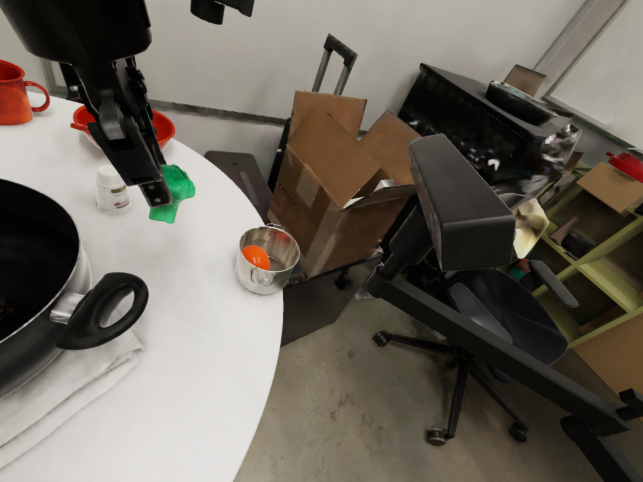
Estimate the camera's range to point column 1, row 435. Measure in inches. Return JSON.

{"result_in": 9.9}

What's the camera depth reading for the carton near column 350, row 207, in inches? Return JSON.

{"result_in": 24.4}

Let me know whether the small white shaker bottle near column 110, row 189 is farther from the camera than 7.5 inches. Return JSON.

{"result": true}

